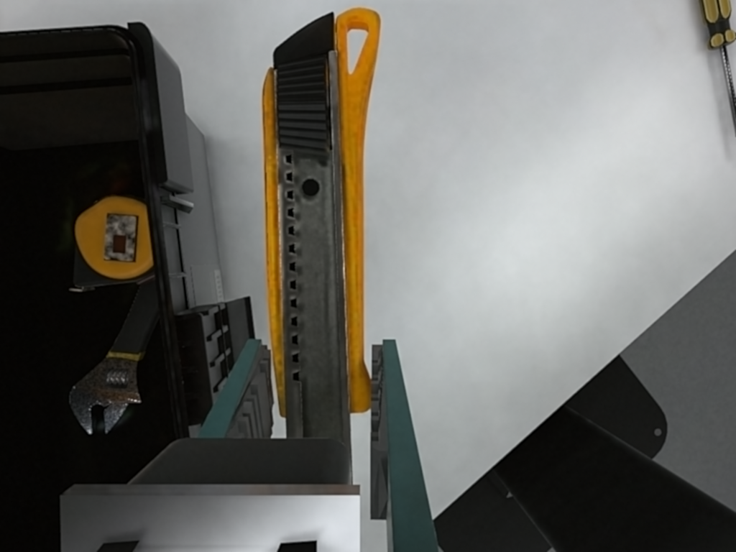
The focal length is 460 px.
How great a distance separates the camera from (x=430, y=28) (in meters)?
0.386

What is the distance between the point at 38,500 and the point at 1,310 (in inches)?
5.79

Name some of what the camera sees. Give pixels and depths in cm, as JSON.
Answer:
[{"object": "utility knife", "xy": [299, 95], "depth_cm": 13.2}, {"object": "screwdriver", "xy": [721, 38], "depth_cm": 39.2}]

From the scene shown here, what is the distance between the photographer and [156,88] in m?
0.231

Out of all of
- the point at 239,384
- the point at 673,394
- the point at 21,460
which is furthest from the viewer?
the point at 673,394

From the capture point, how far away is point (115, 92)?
27.5 cm

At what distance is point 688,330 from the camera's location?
1.227 meters

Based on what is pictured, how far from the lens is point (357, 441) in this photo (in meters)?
0.395

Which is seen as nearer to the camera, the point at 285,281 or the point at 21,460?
the point at 285,281

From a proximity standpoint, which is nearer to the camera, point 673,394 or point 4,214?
point 4,214

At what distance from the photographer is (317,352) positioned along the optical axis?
5.30 inches

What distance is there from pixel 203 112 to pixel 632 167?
37.5 centimetres

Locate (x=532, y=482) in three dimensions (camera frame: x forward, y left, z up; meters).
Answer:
(0.553, -0.201, -0.251)

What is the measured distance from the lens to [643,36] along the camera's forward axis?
0.402m

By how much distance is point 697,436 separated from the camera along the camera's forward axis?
1.242 m

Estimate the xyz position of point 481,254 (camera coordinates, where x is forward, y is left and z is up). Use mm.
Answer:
(398, -99, 19)

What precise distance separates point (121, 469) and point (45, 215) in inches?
8.46

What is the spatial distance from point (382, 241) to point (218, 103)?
17.6 centimetres
